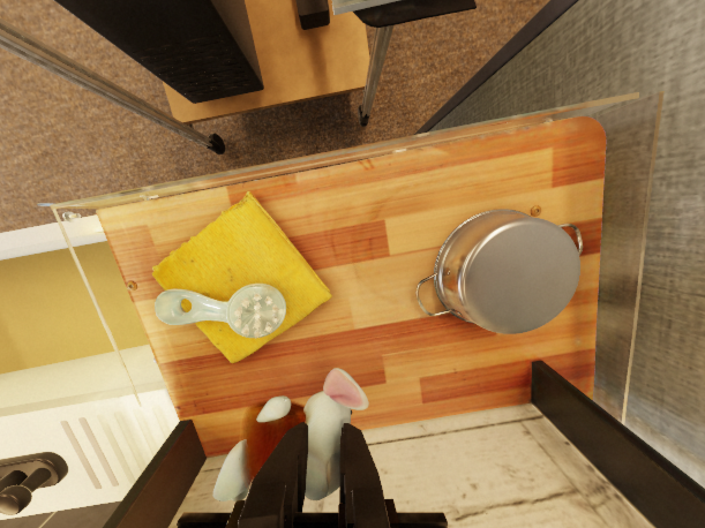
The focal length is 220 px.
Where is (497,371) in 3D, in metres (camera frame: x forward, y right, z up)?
(0.208, 0.132, -0.099)

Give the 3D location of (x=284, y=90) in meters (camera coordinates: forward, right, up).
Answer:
(0.452, -0.148, 0.368)

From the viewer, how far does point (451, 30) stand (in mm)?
588

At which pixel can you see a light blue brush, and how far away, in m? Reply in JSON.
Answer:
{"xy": [253, 311], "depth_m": 0.158}

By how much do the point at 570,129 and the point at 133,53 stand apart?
21.35 inches

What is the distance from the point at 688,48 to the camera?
0.144 meters

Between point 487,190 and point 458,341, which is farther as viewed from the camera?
point 458,341

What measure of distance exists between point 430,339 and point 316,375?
4.23 inches

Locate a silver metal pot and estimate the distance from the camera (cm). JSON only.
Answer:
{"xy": [516, 289], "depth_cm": 15.6}

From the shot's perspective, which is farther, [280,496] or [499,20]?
[499,20]

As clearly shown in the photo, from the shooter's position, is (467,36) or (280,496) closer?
(280,496)

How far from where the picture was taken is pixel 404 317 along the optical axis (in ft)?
0.629

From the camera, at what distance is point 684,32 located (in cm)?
14.3

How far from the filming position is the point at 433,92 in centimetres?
61.9

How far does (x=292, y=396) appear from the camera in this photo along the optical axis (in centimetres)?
20.4

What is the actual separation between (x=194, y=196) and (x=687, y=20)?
345 millimetres

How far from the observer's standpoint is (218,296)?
16.8 cm

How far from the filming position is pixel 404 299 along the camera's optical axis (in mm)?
188

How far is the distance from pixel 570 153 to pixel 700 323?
0.153 meters
